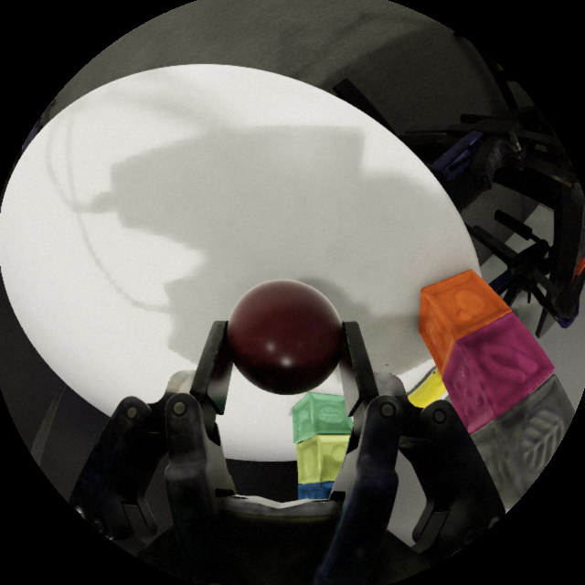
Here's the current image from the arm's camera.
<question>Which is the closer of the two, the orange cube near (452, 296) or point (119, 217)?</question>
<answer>Closer: point (119, 217)</answer>
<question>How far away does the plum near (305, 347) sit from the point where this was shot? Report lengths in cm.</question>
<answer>It's roughly 7.3 centimeters from the lens.</answer>
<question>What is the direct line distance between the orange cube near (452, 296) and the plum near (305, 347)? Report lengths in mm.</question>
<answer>Around 124 millimeters.</answer>
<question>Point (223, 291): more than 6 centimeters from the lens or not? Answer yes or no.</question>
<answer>yes</answer>
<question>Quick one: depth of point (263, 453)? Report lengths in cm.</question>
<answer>That's 51.4 centimeters.</answer>
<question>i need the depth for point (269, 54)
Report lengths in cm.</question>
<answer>Around 41.2 centimeters.</answer>
